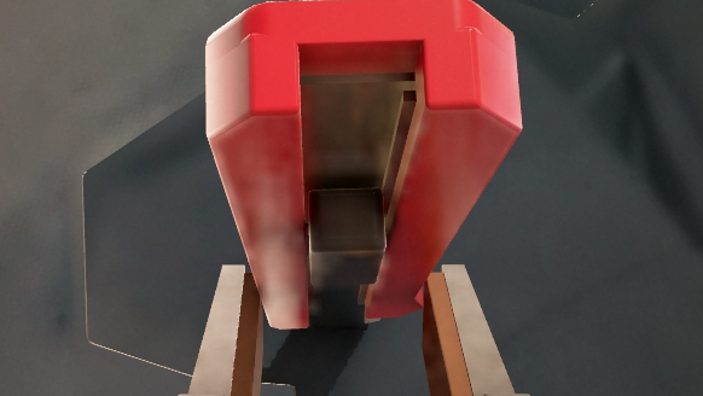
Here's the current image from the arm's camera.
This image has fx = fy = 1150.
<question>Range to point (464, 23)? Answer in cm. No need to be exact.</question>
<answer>10 centimetres.</answer>
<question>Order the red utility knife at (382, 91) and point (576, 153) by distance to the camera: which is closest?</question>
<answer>The red utility knife at (382, 91).</answer>
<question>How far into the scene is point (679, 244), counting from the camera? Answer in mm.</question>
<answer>324 millimetres.</answer>
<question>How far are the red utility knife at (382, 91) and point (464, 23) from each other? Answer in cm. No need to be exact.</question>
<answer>1 centimetre.</answer>
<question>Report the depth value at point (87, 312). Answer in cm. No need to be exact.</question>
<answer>23 centimetres.</answer>
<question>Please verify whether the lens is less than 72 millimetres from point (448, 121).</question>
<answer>No.</answer>
